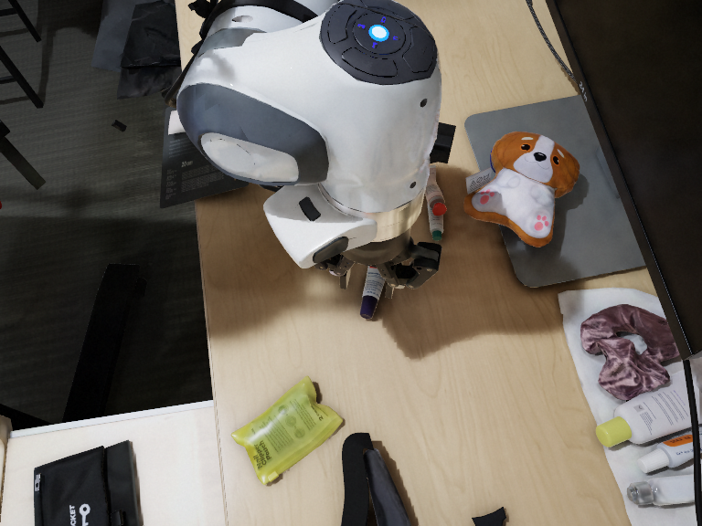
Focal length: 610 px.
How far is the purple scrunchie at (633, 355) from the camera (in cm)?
60.3
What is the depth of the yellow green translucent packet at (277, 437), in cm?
59.0
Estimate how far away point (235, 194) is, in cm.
75.1
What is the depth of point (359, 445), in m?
0.57
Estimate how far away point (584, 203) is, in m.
0.72
